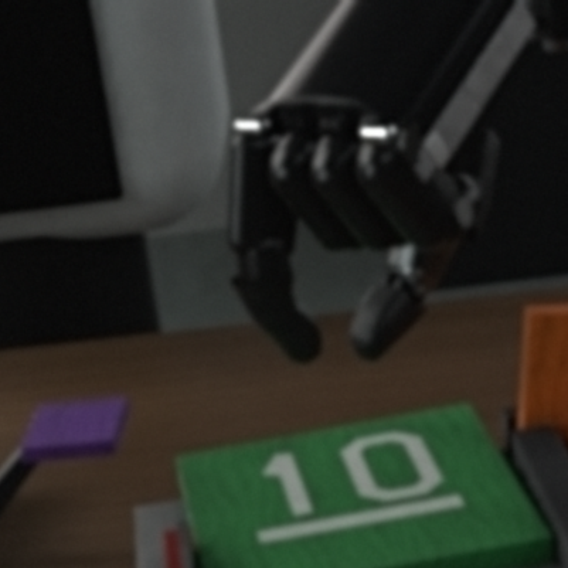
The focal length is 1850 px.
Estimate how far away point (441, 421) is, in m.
0.684
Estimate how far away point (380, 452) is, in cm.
66.8
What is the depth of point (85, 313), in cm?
110.6
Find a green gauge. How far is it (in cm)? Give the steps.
Location: (320, 527)
Opposite edges: (194, 541), (516, 481)
Span in the image = √((516 - 194)² + (541 - 481)²) = 328 px
Physical span ≈ 11.2 cm
Distance = focal length · physical span / span in the image = 1850 · 11.2 / 328 = 63.2 cm
